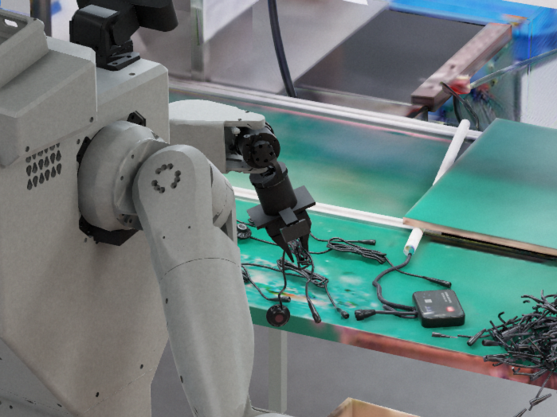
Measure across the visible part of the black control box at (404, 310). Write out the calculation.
True span ~ 18.2 cm
Edge pixels: (354, 314), (462, 307)
Span in the image = sqrt((462 - 354)**2 + (314 - 307)**2) = 108 px
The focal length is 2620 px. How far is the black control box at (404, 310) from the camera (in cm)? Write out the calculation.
Depth = focal length * true span / span in the image = 2620 * 18.2 / 108 = 441.5 cm
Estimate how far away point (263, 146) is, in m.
4.082
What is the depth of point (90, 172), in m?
3.612
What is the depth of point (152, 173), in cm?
358.9
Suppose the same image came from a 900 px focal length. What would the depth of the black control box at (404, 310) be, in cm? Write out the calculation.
Depth = focal length * true span / span in the image = 900 * 18.2 / 108 = 151.7 cm
